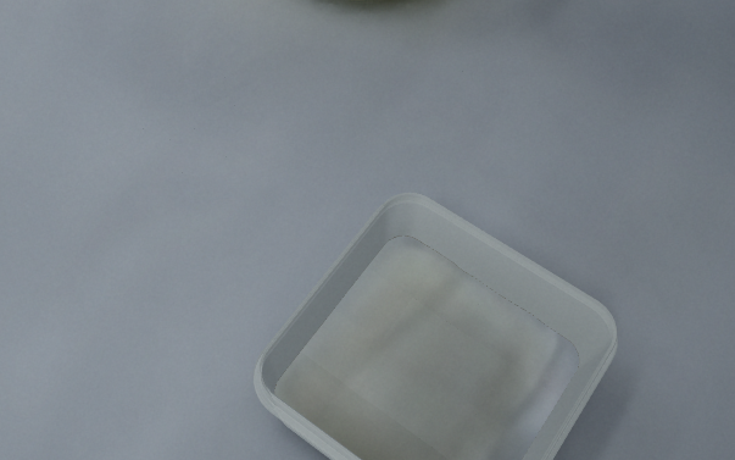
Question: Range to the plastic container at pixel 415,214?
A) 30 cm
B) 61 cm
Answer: A)

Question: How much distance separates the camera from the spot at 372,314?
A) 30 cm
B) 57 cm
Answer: A)

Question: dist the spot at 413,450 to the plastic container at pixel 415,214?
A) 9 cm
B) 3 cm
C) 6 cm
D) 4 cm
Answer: A)

